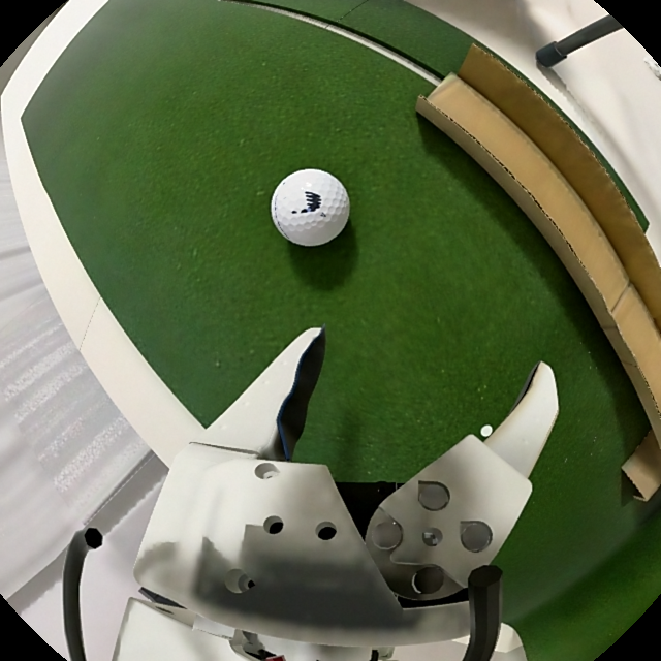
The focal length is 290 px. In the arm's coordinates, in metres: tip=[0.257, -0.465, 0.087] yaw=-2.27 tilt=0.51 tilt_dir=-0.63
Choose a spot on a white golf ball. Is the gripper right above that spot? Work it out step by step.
White golf ball: at (307, 199)
Going straight down, the gripper lands at: (367, 318)
Error right in the picture: about -0.026 m
Error up in the picture: about 0.062 m
Picture right, in the arm's axes = (cos(yaw), sin(yaw)) = (cos(-2.27), sin(-2.27)) = (-0.644, -0.765)
Picture up, in the arm's axes = (-sin(yaw), cos(yaw)) = (0.765, -0.644)
Move = error right * picture right + error up * picture up = -0.026 * (-0.644, -0.765) + 0.062 * (0.765, -0.644) = (0.064, -0.020) m
Goal = tip + move = (0.257, -0.465) + (0.064, -0.020) = (0.321, -0.485) m
Distance to move = sqrt(0.064^2 + (-0.020)^2) = 0.067 m
Lined up (within 0.02 m)? 0.067 >= 0.02, so no
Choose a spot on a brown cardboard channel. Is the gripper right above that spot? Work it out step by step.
Brown cardboard channel: at (553, 177)
Going straight down, the gripper lands at: (367, 318)
Error right in the picture: about 0.135 m
Error up in the picture: about 0.099 m
Picture right, in the arm's axes = (cos(yaw), sin(yaw)) = (cos(-2.27), sin(-2.27)) = (-0.644, -0.765)
Picture up, in the arm's axes = (-sin(yaw), cos(yaw)) = (0.765, -0.644)
Move = error right * picture right + error up * picture up = 0.135 * (-0.644, -0.765) + 0.099 * (0.765, -0.644) = (-0.011, -0.167) m
Goal = tip + move = (0.257, -0.465) + (-0.011, -0.167) = (0.246, -0.632) m
Distance to move = sqrt((-0.011)^2 + (-0.167)^2) = 0.167 m
Lined up (within 0.02 m)? 0.167 >= 0.02, so no
